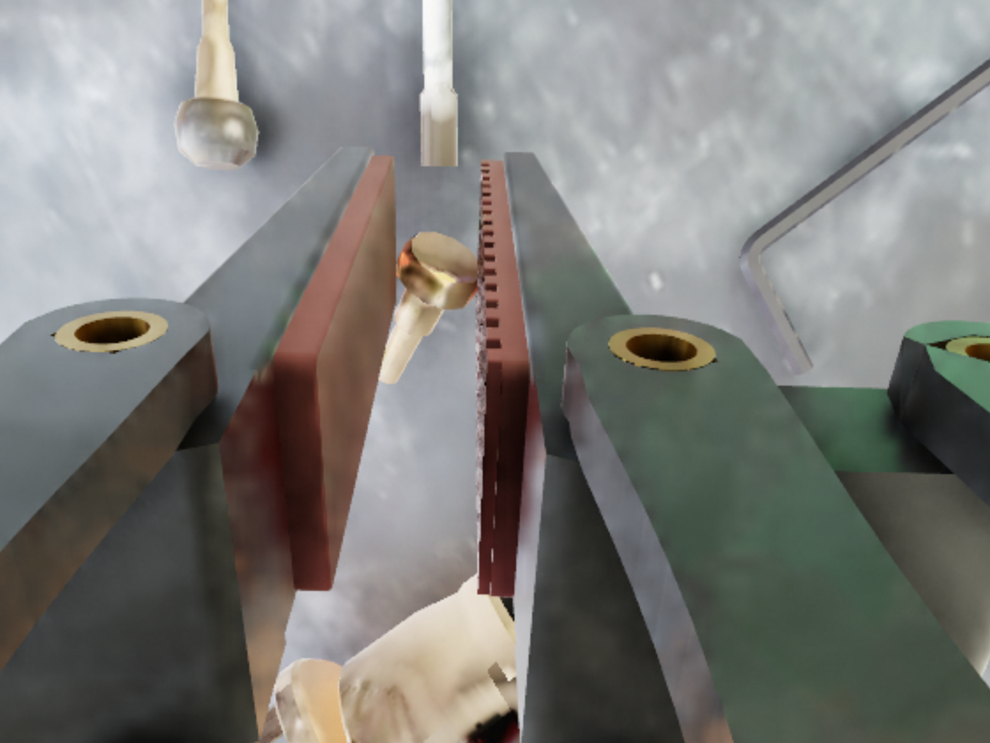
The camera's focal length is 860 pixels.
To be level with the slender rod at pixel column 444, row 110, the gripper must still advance 2.5 centimetres.
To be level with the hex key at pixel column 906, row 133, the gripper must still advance 2.9 centimetres.
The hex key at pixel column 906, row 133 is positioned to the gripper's right.
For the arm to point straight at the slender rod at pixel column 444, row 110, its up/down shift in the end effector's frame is 1.3 centimetres up.
